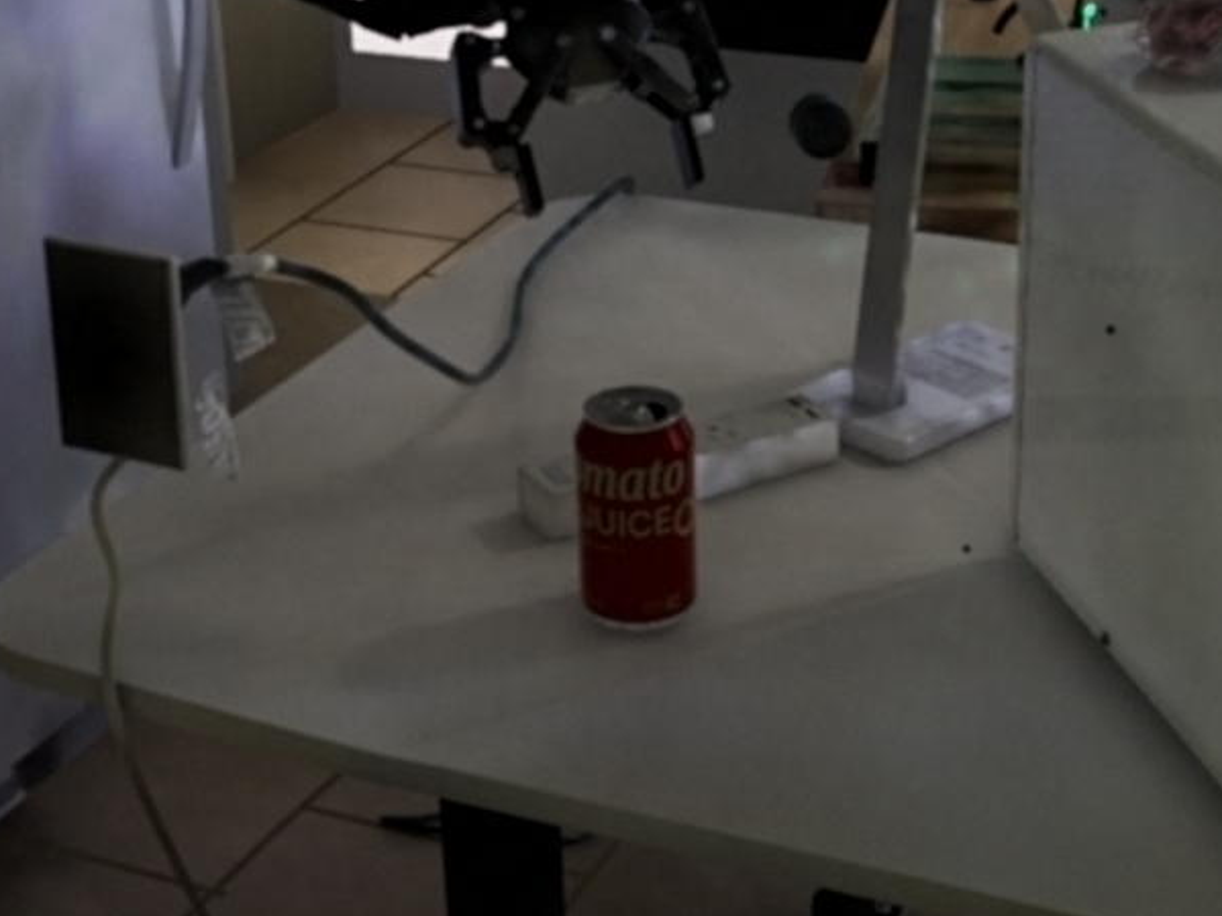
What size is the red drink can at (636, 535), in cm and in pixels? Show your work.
Actual size: about 13.2 cm
Opposite edges: (633, 385), (638, 630)
Apparent size = sqrt((638 - 633)^2 + (630 - 385)^2) = 245 px
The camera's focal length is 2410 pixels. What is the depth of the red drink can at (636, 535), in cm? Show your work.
Distance from the camera = focal length * actual size / apparent size = 2410 * 13.2 / 245 = 129.8 cm
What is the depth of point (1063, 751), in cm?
119.5
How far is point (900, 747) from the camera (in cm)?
120.0
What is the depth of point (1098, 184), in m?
1.19
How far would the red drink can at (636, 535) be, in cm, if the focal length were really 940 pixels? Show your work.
Distance from the camera = focal length * actual size / apparent size = 940 * 13.2 / 245 = 50.6 cm
